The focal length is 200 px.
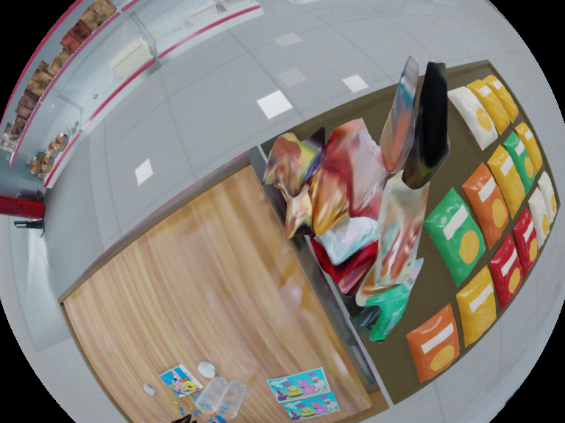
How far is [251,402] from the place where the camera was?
41.1 cm

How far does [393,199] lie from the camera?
0.41 meters

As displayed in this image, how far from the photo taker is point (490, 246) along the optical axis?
36.2 centimetres

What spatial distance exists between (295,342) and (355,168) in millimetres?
431

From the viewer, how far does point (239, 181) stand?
48.3 centimetres

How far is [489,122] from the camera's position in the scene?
368 mm

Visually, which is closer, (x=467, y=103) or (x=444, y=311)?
(x=444, y=311)

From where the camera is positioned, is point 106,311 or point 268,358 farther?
point 106,311

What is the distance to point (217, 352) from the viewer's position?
44.0 cm

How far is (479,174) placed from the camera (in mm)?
376

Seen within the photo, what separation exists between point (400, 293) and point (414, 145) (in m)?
0.32

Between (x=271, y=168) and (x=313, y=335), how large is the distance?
1.319 ft

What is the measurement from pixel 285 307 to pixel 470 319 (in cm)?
52.4

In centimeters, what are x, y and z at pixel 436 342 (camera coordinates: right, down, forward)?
(38.6, 32.9, 33.1)

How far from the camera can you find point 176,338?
0.45m

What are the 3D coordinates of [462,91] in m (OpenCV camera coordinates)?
(0.593, -0.397, 0.399)

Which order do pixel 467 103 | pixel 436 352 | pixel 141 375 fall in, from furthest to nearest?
pixel 141 375 → pixel 467 103 → pixel 436 352

